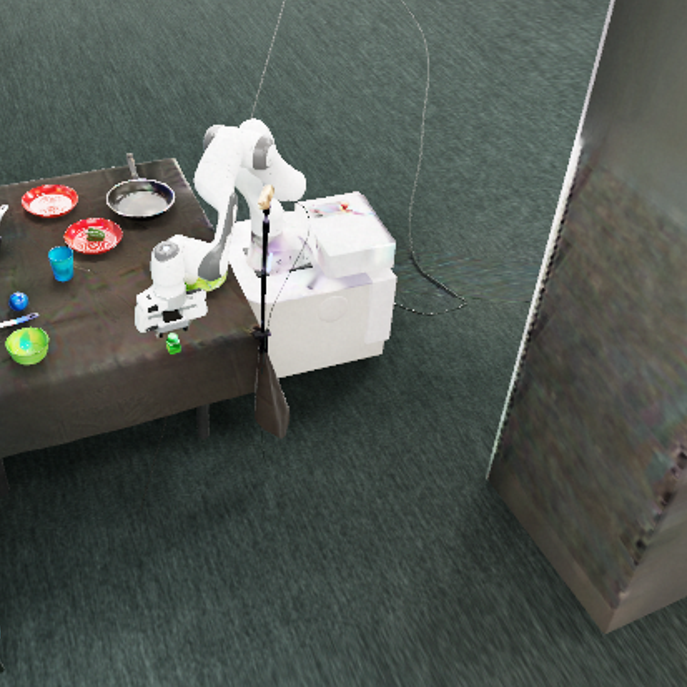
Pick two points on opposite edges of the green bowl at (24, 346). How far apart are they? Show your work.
Actual span ≈ 11.6 cm
Edge pixels: (5, 345), (48, 345)
Span in the image = 48 - 5 = 43 px
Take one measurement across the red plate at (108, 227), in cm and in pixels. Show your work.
Actual span ≈ 18.2 cm
Edge pixels: (65, 236), (121, 236)
Span in the image = 121 - 65 = 56 px
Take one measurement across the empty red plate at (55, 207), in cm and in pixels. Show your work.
Actual span ≈ 18.2 cm
Edge pixels: (22, 201), (76, 201)
Span in the image = 76 - 22 = 54 px
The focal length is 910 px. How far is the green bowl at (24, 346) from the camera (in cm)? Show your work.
Depth = focal length × actual span / span in the image = 910 × 11.6 / 43 = 245.5 cm
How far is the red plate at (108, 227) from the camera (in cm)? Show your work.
Depth = focal length × actual span / span in the image = 910 × 18.2 / 56 = 295.8 cm
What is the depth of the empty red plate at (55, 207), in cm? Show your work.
Depth = focal length × actual span / span in the image = 910 × 18.2 / 54 = 306.7 cm
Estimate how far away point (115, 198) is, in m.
3.176
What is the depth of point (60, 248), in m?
2.831
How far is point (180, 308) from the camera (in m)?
2.519
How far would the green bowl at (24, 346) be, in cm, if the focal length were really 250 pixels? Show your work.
Depth = focal length × actual span / span in the image = 250 × 11.6 / 43 = 67.4 cm
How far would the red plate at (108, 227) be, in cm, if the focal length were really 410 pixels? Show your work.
Depth = focal length × actual span / span in the image = 410 × 18.2 / 56 = 133.2 cm
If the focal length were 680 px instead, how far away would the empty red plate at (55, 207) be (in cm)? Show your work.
Depth = focal length × actual span / span in the image = 680 × 18.2 / 54 = 229.2 cm
